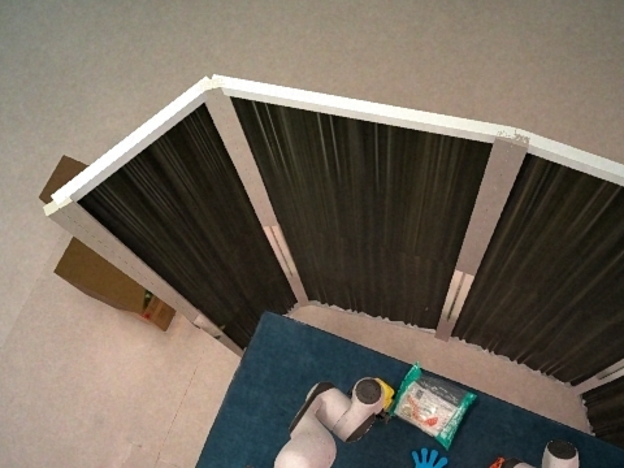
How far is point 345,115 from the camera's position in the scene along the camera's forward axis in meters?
1.416

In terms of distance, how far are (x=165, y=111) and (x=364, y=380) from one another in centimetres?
89.3

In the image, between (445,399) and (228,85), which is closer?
(228,85)

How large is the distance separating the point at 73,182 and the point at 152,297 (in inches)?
58.83

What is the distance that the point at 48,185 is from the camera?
2856 mm

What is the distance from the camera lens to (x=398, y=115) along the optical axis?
1379mm

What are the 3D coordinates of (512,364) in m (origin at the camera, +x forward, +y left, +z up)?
(2.909, -0.810, -0.527)

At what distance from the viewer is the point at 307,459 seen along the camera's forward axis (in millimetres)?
1608

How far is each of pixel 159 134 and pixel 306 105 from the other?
0.969 feet

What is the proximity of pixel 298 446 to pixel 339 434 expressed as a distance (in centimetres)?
29.6

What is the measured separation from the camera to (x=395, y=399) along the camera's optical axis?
2215 mm

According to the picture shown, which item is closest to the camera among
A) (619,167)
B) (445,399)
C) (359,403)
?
(619,167)

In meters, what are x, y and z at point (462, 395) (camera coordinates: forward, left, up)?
(2.189, -0.455, -0.491)

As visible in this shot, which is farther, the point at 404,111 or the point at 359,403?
the point at 359,403

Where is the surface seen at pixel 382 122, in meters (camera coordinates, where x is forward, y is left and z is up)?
(1.409, -0.138, 0.216)

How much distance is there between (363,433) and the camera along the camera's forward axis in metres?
1.897

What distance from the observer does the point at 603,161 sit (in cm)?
131.3

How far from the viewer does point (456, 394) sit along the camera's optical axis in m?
2.188

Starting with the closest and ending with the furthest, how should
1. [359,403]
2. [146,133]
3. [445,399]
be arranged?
[146,133], [359,403], [445,399]

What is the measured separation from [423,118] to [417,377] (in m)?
1.074

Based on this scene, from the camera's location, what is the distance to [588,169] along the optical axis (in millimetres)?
1328

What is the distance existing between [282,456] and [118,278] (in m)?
1.464

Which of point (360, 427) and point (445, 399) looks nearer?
point (360, 427)
